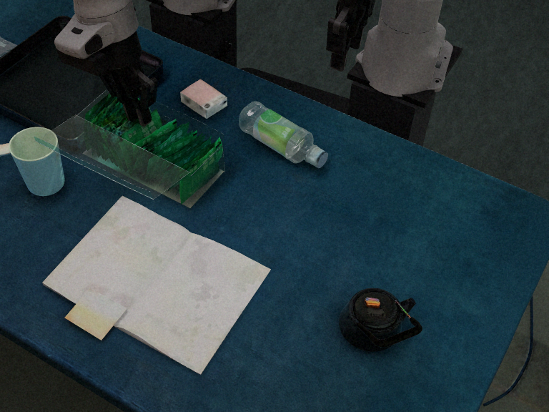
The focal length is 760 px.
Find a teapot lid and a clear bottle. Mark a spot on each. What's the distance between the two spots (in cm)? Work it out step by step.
Teapot lid: pixel (377, 310), depth ~ 112.3 cm
Clear bottle: pixel (261, 116), depth ~ 138.7 cm
Difference in the image plane ~ 36.0 cm
Depth difference = 138.7 - 112.3 = 26.4 cm
Distance = sqrt(difference in the image plane**2 + depth difference**2) = sqrt(36.0**2 + 26.4**2) = 44.6 cm
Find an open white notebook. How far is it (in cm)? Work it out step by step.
Position in the image: (118, 280)
Edge pixels: (73, 248), (232, 327)
Size in the image = sqrt((232 - 73)**2 + (327 - 248)**2) = 178 px
Actual size ~ 29.5 cm
Depth = focal length * actual size / size in the image = 760 * 29.5 / 178 = 126.0 cm
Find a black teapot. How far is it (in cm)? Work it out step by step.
Position in the image: (377, 339)
Edge pixels: (342, 334), (414, 300)
Size in the image = sqrt((414 - 342)**2 + (334 - 300)**2) = 80 px
Actual size ~ 11.9 cm
Depth = focal length * actual size / size in the image = 760 * 11.9 / 80 = 113.0 cm
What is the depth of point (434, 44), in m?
1.471
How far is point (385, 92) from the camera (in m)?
1.513
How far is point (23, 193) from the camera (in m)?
1.321
